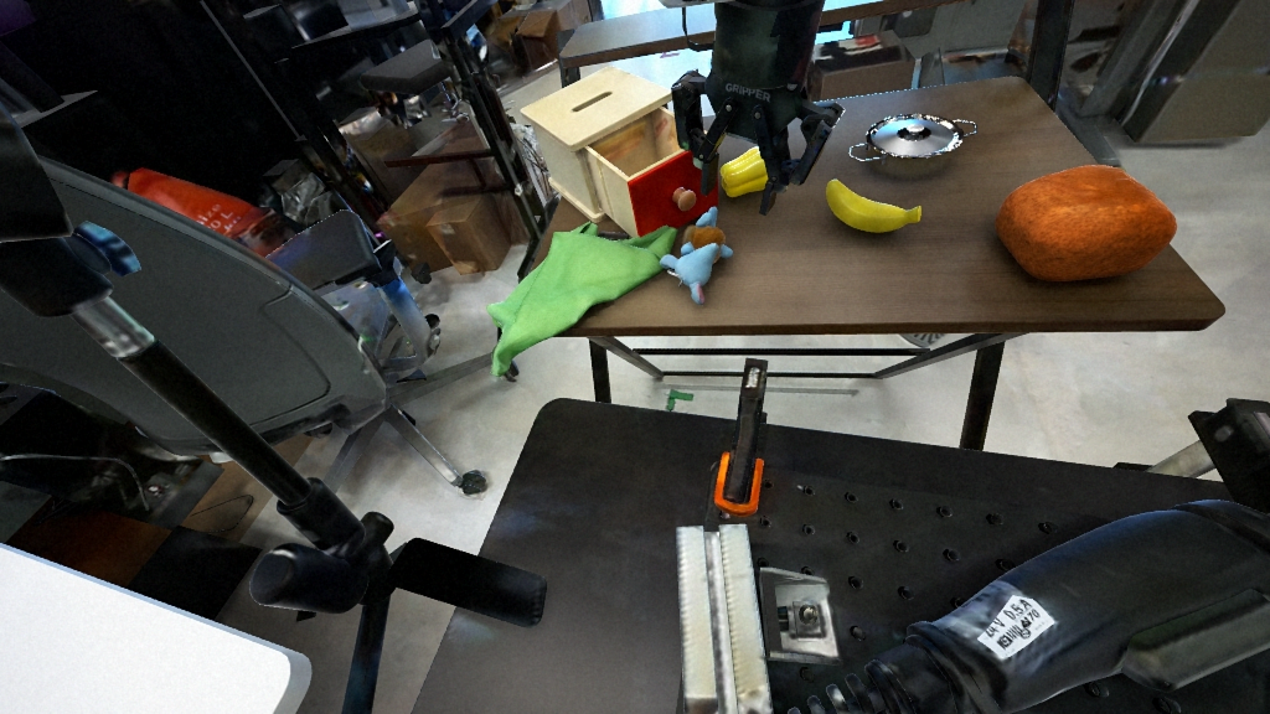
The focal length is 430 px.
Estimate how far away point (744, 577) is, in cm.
22.6
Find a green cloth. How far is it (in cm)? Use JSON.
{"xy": [578, 258], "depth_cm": 50.3}
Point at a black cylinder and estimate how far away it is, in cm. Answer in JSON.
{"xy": [1202, 563], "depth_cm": 19.0}
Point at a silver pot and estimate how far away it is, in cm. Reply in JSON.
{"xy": [878, 164], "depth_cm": 51.8}
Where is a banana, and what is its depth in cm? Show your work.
Location: (846, 203)
Edge pixels: (826, 197), (906, 223)
Size in pixels = √((906 − 826)² + (223 − 197)²) = 84 px
True size ≈ 8.4 cm
Depth = focal length × true size / size in pixels = 430 × 8.4 / 84 = 43.0 cm
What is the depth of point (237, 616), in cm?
105.9
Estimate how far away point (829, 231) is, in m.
0.48
